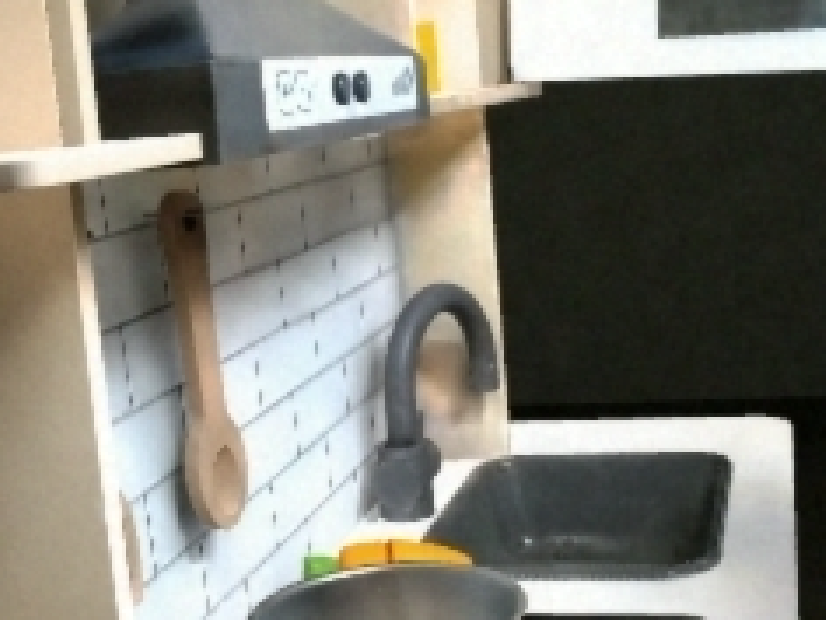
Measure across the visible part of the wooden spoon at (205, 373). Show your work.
Physical span ≈ 15.1 cm
Edge pixels: (186, 189), (222, 528)
Span in the image = √((222 − 186)² + (528 − 189)²) = 341 px
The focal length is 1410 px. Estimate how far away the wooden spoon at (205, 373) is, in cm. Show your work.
Distance = focal length × physical span / span in the image = 1410 × 15.1 / 341 = 62.4 cm
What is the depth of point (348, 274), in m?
0.900
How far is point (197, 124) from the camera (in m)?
0.427
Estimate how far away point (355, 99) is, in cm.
56.1
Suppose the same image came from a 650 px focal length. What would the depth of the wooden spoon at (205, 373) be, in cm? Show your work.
Distance = focal length × physical span / span in the image = 650 × 15.1 / 341 = 28.8 cm
